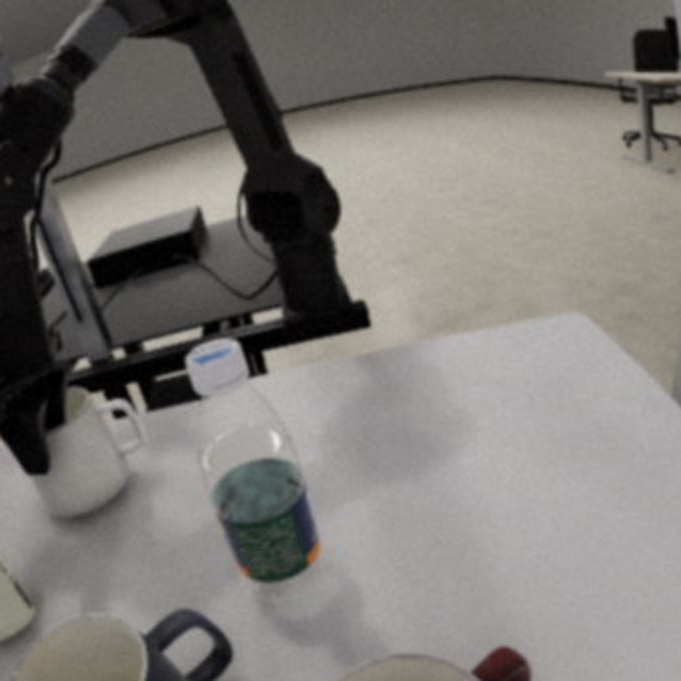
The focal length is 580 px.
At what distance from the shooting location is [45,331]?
1.336 ft

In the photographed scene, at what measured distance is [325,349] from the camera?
2227 millimetres

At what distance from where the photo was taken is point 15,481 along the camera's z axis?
539 mm

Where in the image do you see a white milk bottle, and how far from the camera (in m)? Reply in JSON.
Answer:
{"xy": [3, 595], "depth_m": 0.336}

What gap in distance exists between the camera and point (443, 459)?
0.47m

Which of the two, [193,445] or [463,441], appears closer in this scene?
[463,441]

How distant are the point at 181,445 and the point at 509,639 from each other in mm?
363

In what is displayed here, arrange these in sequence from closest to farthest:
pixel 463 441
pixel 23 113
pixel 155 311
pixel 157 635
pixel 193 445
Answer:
pixel 157 635
pixel 23 113
pixel 463 441
pixel 193 445
pixel 155 311

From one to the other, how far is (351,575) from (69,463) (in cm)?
26.0

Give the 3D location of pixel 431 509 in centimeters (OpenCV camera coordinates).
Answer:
(6.9, 12.3, 41.6)

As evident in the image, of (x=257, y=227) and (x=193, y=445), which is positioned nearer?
(x=193, y=445)

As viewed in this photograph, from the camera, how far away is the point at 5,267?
0.36 metres

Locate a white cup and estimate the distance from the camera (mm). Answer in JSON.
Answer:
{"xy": [93, 465], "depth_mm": 467}

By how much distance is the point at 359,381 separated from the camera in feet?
1.96

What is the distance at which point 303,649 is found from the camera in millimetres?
321

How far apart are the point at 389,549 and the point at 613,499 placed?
0.17 m

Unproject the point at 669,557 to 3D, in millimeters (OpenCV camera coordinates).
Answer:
(227, 133, 331)

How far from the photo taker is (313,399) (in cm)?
58.1

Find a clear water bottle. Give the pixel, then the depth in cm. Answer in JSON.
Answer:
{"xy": [259, 531], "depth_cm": 32.0}

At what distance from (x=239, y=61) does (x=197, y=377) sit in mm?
385
